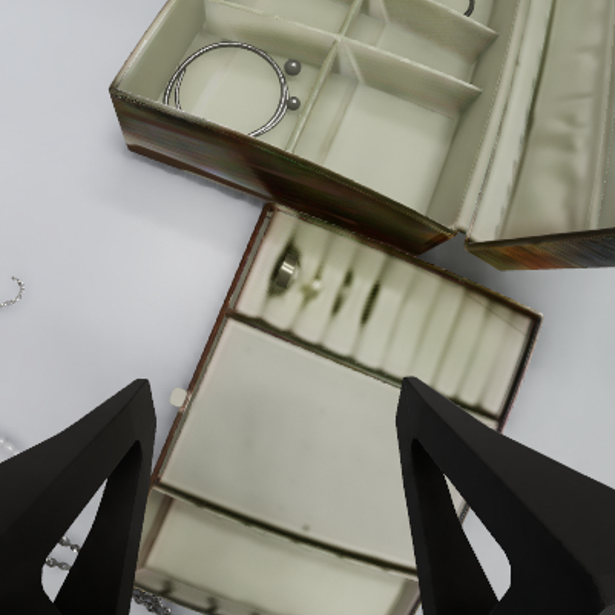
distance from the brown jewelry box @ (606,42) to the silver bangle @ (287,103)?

17.6 cm.

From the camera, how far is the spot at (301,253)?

24.9 cm.

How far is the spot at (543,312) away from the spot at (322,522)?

18.0 cm.

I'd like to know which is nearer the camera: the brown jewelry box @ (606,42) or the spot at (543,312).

The brown jewelry box @ (606,42).

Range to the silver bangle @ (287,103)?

26.8 cm.

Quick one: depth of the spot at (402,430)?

11.4 cm.

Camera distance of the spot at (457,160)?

25.1 cm.

